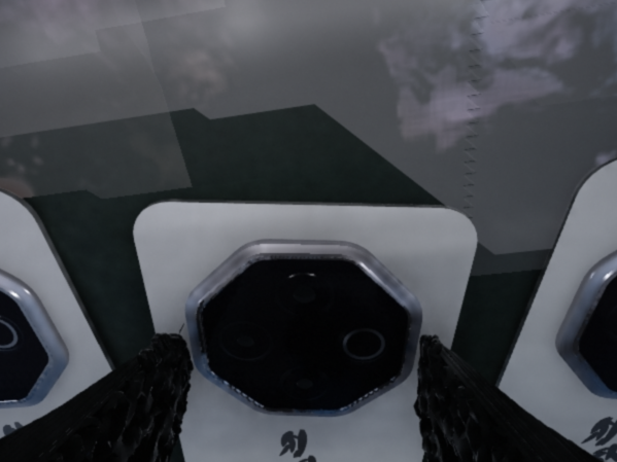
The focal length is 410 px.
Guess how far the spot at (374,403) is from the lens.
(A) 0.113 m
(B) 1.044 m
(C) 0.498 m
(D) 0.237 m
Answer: A
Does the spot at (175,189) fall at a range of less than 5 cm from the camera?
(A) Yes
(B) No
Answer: B
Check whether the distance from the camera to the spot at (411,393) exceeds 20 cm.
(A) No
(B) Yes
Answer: A
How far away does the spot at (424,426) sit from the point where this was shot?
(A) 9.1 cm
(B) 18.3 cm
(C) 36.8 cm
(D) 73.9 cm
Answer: A
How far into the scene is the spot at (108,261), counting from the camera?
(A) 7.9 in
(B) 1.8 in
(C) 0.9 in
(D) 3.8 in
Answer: D
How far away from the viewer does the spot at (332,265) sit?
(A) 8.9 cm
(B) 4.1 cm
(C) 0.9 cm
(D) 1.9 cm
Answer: A
